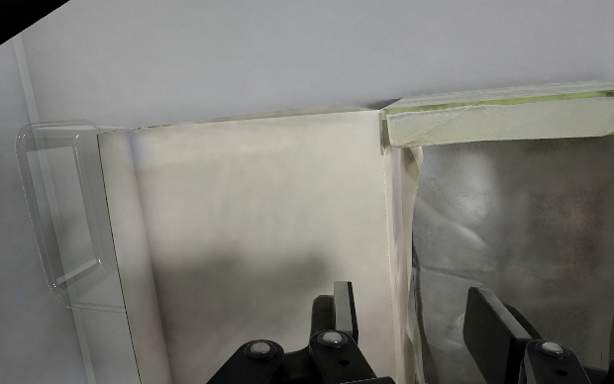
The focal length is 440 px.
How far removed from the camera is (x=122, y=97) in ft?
1.350

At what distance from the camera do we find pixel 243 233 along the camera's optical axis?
0.238 metres

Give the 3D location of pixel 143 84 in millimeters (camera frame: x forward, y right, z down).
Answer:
(401, -150, -98)

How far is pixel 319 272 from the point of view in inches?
9.48

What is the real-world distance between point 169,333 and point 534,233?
22.3cm

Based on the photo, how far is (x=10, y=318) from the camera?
0.434 meters

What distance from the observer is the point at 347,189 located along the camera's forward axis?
0.230 m

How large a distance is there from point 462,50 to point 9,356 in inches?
19.61

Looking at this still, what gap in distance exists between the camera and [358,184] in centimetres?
22.9

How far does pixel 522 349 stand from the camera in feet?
0.396

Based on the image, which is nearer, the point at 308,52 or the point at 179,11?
the point at 308,52

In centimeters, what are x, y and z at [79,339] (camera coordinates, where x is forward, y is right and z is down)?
(51.3, -26.6, 17.3)

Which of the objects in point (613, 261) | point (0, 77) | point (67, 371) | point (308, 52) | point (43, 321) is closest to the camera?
point (613, 261)

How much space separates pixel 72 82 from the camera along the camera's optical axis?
0.425 meters

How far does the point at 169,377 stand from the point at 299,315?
3.36 inches

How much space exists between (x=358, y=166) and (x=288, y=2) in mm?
180

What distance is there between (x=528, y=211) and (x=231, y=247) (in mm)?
174

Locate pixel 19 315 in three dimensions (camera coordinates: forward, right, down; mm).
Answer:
(443, -290, 124)

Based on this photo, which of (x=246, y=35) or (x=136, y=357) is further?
(x=246, y=35)

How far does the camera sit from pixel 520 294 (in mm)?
273

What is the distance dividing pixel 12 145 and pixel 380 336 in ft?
1.312

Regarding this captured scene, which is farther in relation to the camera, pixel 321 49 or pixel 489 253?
pixel 321 49

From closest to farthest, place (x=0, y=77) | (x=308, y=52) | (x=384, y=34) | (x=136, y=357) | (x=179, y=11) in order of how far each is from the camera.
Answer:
(x=136, y=357), (x=384, y=34), (x=308, y=52), (x=179, y=11), (x=0, y=77)
